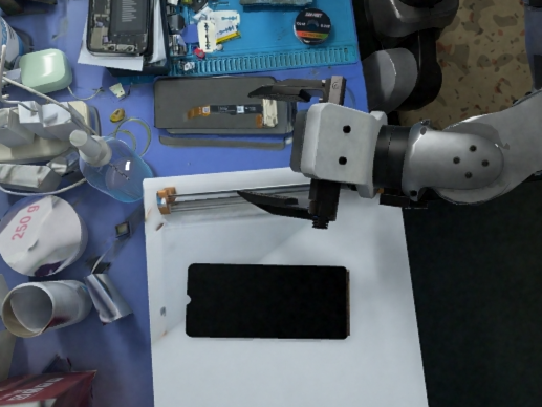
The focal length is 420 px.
the point at (36, 393) depth (cm) = 40
the hollow white cylinder at (24, 301) depth from viewpoint (cm) = 44
lens-to-point at (312, 348) distance (cm) = 42
